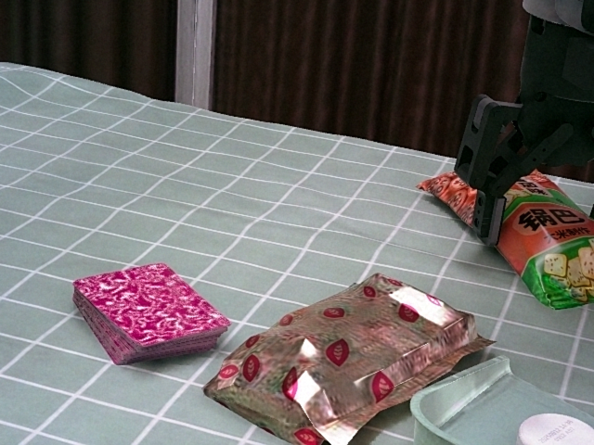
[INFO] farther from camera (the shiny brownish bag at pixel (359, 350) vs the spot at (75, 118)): the spot at (75, 118)
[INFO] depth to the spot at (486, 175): 76.0cm
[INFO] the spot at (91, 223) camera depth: 79.6cm
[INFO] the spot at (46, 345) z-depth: 63.7cm
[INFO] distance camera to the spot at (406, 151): 98.3cm
